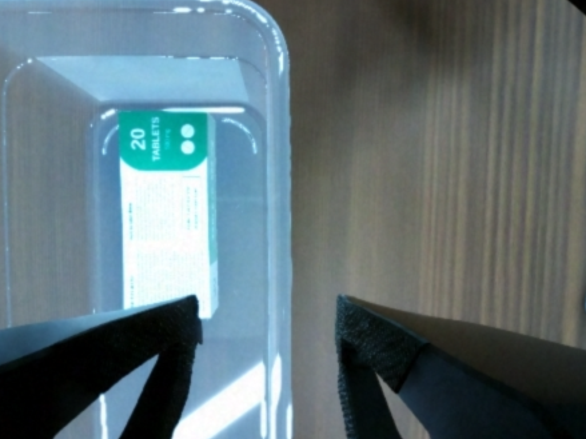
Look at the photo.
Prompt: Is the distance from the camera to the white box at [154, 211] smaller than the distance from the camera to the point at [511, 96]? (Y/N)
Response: Y.

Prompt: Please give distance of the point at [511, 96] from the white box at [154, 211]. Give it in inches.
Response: 9.1 in.

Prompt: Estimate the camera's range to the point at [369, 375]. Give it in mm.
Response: 80 mm.

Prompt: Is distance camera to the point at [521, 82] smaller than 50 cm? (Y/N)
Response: Y.

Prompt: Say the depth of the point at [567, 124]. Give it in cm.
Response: 22.2 cm.

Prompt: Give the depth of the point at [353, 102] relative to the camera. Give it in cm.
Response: 21.7 cm.

